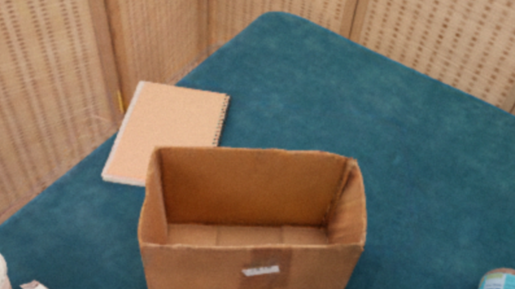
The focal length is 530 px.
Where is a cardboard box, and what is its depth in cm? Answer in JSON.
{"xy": [314, 233], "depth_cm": 71.6}
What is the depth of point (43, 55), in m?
1.25
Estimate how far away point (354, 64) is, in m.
0.98
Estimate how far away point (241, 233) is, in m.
0.71
